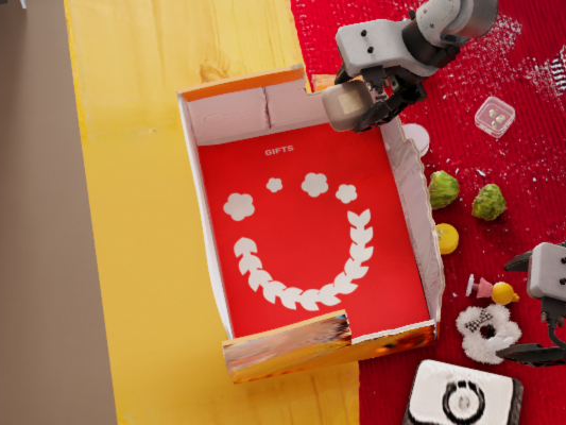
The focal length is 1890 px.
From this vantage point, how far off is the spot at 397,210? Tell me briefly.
Approximately 6.7 ft.
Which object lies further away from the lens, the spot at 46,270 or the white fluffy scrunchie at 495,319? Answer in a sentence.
The spot at 46,270 is more distant.
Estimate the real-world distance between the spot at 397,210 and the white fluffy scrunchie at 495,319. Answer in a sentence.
That's roughly 0.5 ft.
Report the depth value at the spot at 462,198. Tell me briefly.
About 6.7 ft.
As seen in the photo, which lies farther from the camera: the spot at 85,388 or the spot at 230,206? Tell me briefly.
the spot at 85,388
